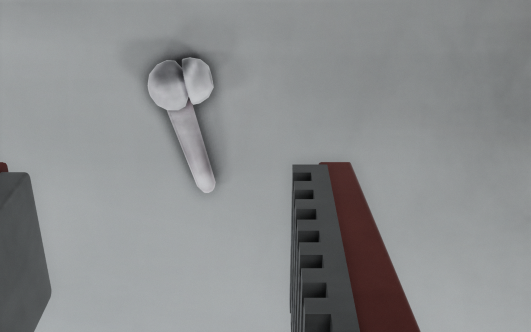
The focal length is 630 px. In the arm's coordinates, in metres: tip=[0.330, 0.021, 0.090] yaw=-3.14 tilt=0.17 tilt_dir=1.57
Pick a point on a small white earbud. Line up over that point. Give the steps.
Small white earbud: at (195, 81)
Spot straight below the gripper: (192, 95)
Offset right in the image ~ 0.000 m
Offset up in the image ~ 0.002 m
Image right, in the arm's axes = (cos(yaw), sin(yaw)) = (cos(-3.14), sin(-3.14)) = (-1.000, -0.002)
Image up, in the arm's axes = (-sin(yaw), cos(yaw)) = (0.002, -1.000)
Move = offset right * image right + offset up * image up = 0.000 * (-1.000, -0.002) + 0.002 * (0.002, -1.000) = (0.000, -0.002) m
Target = tip + move = (0.330, 0.021) + (0.000, -0.002) = (0.330, 0.019) m
Distance to move = sqrt(0.000**2 + (-0.002)**2) = 0.002 m
Lined up before the move (within 0.02 m)? 0.002 < 0.02, so yes
